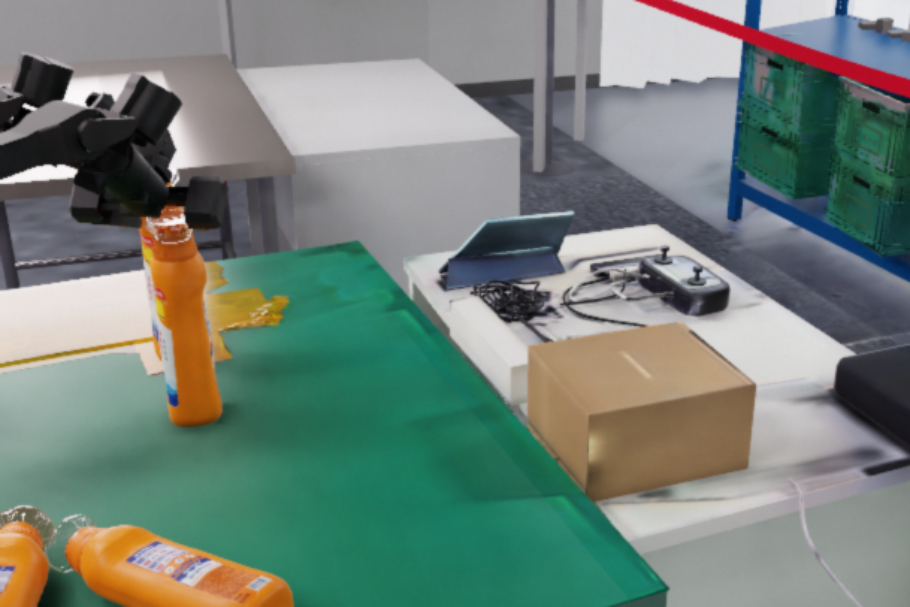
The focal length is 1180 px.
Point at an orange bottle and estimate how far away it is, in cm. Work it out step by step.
Location: (186, 344)
Endpoints: (175, 243), (196, 426)
Size in pixels = √((196 - 175)² + (426 - 243)²) = 184 px
Actual size ≈ 25.8 cm
Distance = focal length × actual size / size in pixels = 1180 × 25.8 / 184 = 165.5 cm
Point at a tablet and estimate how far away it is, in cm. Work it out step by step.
Location: (508, 239)
Endpoints: (450, 257), (563, 240)
Size in pixels = √((563 - 450)² + (257 - 240)²) = 114 px
Actual size ≈ 21.6 cm
Distance = focal length × actual size / size in pixels = 1180 × 21.6 / 114 = 223.6 cm
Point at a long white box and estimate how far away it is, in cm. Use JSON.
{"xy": [508, 377], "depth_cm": 171.8}
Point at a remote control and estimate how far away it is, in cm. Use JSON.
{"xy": [692, 280], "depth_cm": 205.6}
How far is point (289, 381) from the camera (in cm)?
174.9
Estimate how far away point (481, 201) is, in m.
3.074
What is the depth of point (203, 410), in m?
1.606
